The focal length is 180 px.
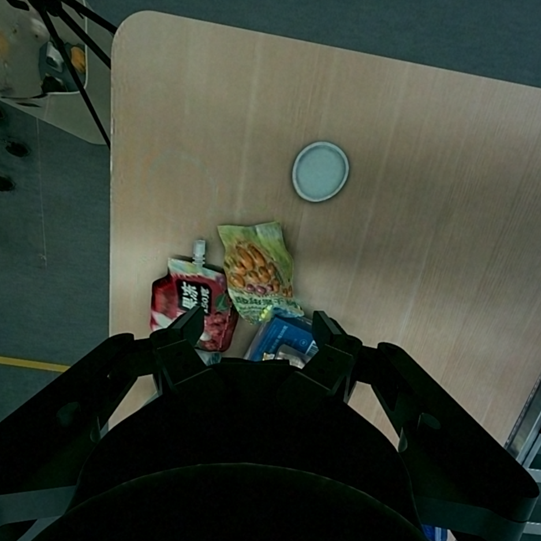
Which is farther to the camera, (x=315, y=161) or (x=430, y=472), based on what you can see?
(x=315, y=161)

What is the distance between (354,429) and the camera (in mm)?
55

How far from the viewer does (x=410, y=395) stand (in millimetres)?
71

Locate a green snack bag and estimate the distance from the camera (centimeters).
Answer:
(246, 259), 23.1 centimeters

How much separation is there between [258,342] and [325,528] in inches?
9.04

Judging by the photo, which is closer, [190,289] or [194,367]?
[194,367]

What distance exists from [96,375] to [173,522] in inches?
2.97

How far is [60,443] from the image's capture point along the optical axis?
5.0cm

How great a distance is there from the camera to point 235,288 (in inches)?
9.00

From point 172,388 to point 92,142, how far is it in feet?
4.184

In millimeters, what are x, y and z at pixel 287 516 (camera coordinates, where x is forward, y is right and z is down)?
(19, 2, 26)

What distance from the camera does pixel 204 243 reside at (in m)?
0.240

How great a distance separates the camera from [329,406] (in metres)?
0.061

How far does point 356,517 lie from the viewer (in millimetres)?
21

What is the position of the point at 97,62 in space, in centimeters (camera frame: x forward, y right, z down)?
(54.3, -54.7, -65.0)

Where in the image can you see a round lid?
(313,171)

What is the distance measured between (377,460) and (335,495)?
0.124 feet

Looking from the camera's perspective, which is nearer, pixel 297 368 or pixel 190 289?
pixel 297 368

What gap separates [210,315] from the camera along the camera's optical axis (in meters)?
0.240
